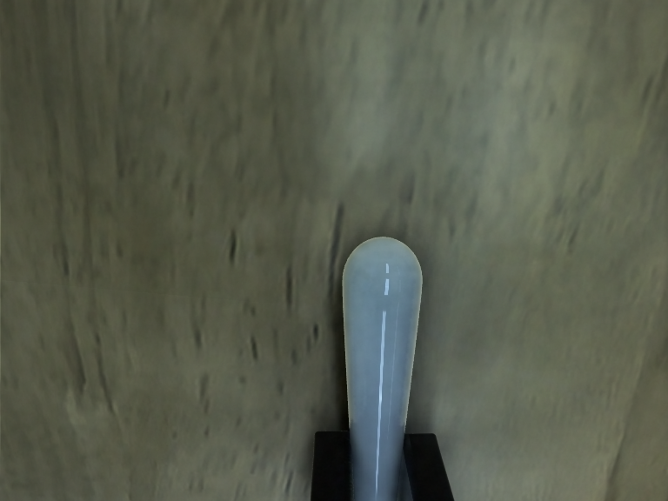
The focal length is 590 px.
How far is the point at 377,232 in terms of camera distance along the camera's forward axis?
0.108 metres

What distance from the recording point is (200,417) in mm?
122

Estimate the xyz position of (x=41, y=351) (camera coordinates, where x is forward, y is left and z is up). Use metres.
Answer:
(0.117, 0.057, -0.020)

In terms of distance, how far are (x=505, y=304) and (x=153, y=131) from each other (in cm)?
7.1

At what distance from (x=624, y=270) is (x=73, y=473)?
119 mm

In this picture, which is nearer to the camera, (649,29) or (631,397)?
(649,29)

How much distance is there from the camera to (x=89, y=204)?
106 mm

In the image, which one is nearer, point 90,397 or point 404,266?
point 404,266

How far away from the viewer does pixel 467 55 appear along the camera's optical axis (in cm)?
9.7

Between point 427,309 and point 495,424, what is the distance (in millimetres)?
30

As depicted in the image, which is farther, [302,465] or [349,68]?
[302,465]

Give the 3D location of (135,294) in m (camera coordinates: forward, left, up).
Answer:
(0.112, 0.038, -0.008)

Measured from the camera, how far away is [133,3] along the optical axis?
9.5cm

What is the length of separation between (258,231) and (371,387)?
34mm

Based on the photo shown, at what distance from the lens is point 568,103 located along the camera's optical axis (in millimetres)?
100

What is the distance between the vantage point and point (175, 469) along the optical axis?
0.415 ft

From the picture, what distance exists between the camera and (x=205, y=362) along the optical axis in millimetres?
117
